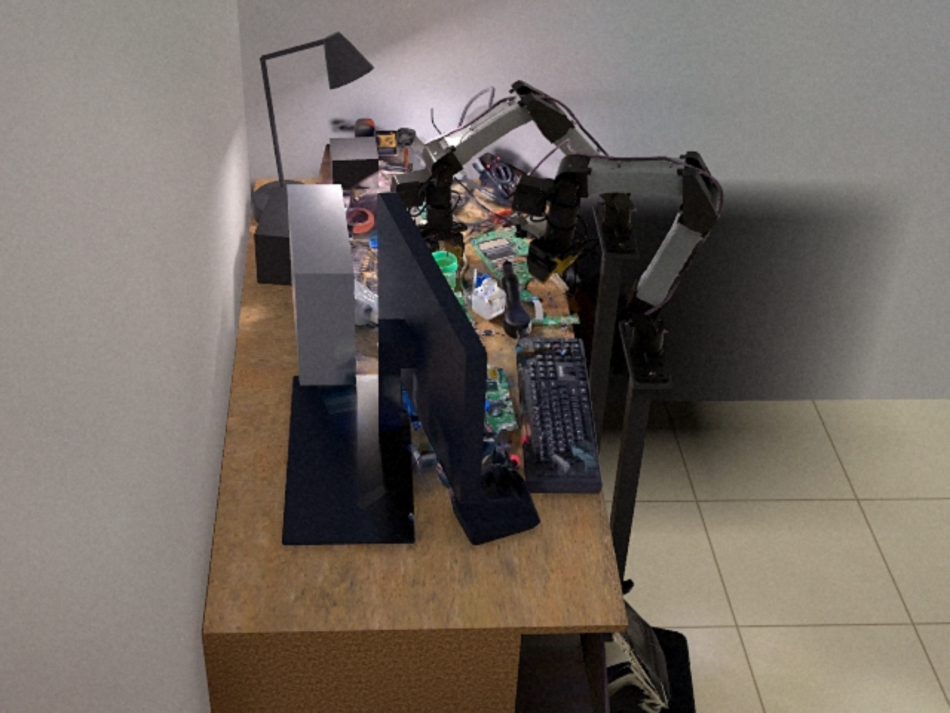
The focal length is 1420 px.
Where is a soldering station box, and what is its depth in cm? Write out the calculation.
Position in the image: (351, 170)
Edges: (357, 136), (360, 188)
Size in pixels = sqrt((360 - 357)**2 + (188 - 136)**2) = 52 px
True size ~ 11.9 cm
Depth = focal length * true size / size in pixels = 1420 * 11.9 / 52 = 325.0 cm
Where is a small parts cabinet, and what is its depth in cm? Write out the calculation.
Position in the image: (325, 323)
Edges: (318, 184), (328, 384)
Size in pixels = sqrt((328 - 318)**2 + (384 - 184)**2) = 200 px
True size ~ 41.5 cm
Depth = focal length * true size / size in pixels = 1420 * 41.5 / 200 = 294.6 cm
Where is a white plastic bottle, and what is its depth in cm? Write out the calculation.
Position in the image: (483, 296)
Edges: (489, 278), (489, 319)
Size in pixels = 319 - 278 = 41 px
True size ~ 8.7 cm
Depth = focal length * true size / size in pixels = 1420 * 8.7 / 41 = 301.3 cm
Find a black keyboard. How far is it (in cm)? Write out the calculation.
Position in the image: (564, 437)
Edges: (521, 419), (592, 414)
Size in pixels = sqrt((592 - 521)**2 + (419 - 414)**2) = 71 px
True size ~ 13.6 cm
Depth = focal length * true size / size in pixels = 1420 * 13.6 / 71 = 272.0 cm
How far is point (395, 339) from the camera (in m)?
2.51
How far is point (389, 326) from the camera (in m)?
2.54
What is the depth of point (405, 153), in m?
3.24
